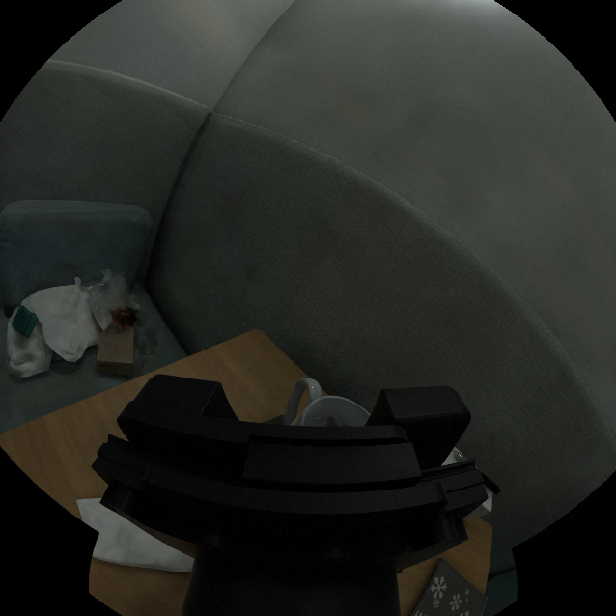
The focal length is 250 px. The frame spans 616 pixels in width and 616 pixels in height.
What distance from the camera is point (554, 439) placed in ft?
0.875

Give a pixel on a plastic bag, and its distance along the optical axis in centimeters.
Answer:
[108, 299], 48.8 centimeters

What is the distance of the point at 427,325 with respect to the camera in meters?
0.387

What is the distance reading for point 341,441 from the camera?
0.125 ft

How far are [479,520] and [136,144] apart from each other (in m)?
1.185

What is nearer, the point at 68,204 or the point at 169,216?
the point at 68,204

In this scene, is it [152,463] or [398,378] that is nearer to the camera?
[152,463]

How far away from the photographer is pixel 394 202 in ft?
1.242

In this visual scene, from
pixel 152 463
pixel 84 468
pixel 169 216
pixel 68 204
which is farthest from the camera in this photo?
pixel 169 216

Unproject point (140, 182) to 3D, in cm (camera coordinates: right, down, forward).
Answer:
(-49.6, -37.3, 54.9)

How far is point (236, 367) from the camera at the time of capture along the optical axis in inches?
13.31

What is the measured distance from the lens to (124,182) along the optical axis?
0.507m

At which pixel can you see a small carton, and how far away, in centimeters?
(122,346), 48.1 centimeters

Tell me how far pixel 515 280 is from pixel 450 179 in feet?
0.731

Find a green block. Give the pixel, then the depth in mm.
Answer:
[28, 325], 288 mm

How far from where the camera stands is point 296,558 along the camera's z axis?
2.7 cm

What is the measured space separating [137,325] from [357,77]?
89.0 centimetres

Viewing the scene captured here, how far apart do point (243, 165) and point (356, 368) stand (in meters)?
0.523

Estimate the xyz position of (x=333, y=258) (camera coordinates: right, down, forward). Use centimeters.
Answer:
(4.7, -9.2, 45.0)

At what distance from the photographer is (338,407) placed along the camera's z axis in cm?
22.3
